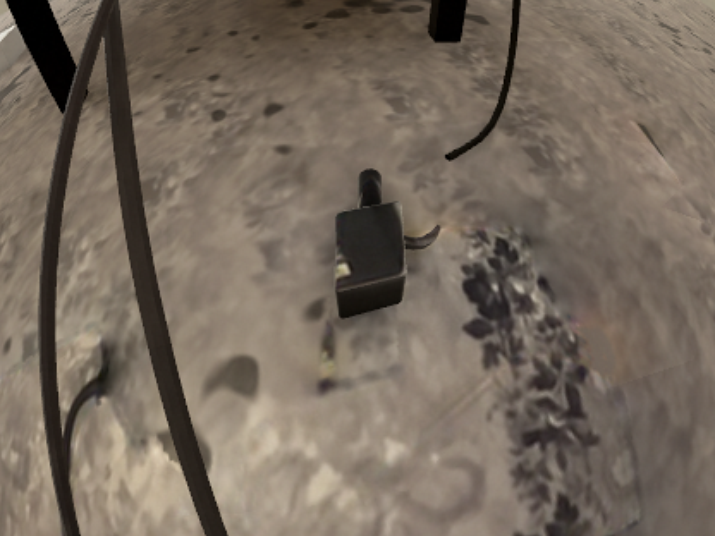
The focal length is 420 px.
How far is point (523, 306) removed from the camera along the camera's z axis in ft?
0.747

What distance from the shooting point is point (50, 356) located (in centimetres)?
8.2

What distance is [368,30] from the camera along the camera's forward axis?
1.383 feet

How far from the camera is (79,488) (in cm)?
17.7

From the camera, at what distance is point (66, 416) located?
0.659 ft

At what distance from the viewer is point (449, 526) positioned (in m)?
0.163

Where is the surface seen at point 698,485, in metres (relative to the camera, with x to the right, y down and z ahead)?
(0.200, 0.124, 0.160)

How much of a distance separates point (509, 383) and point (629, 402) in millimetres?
76

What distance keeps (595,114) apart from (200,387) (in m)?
0.402

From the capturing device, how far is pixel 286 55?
1.284 ft

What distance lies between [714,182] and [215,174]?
449 mm

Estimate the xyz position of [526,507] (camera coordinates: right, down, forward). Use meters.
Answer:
(0.081, 0.115, 0.165)

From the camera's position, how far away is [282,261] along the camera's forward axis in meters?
0.250

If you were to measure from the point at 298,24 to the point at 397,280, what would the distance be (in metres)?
0.385

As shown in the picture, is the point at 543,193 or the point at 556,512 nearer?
the point at 556,512

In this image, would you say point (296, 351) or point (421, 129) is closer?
point (296, 351)
